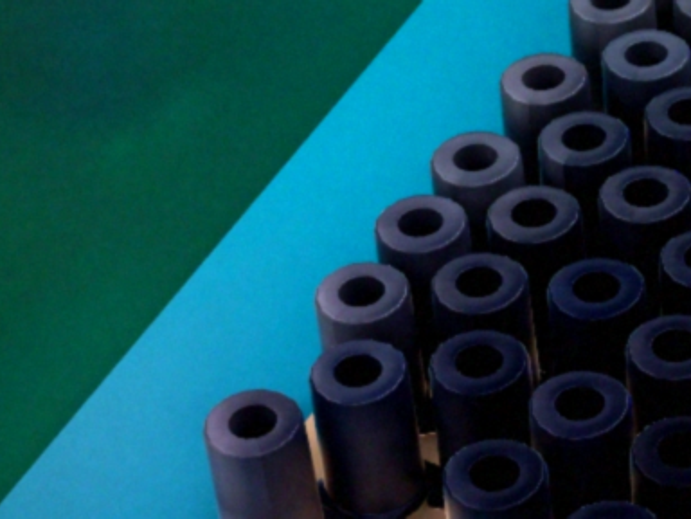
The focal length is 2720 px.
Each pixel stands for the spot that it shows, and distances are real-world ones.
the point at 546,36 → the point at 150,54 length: 0.10 m
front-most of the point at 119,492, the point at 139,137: the point at 119,492
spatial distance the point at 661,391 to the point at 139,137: 0.20 m
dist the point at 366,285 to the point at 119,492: 0.07 m
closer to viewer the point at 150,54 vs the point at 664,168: the point at 664,168
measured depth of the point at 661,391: 0.51 m
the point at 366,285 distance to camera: 0.54 m
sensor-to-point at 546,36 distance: 0.66 m
